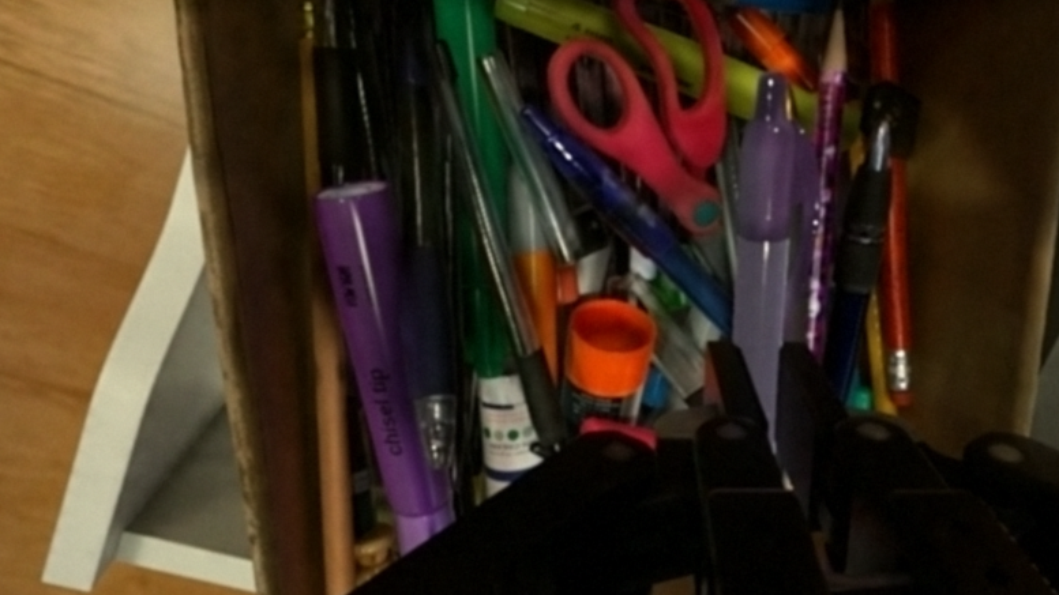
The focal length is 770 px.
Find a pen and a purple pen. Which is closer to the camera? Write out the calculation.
Pen: at (871, 179), depth: about 22.4 cm
Purple pen: at (759, 302), depth: about 15.6 cm
Compare the depths: 15.6 < 22.4
Closer: purple pen
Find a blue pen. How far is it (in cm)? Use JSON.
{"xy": [618, 195], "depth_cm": 22.0}
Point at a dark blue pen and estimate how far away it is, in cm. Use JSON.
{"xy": [421, 323], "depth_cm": 19.5}
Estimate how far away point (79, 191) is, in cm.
67.1
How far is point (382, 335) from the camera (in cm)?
19.8
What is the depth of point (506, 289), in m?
0.214
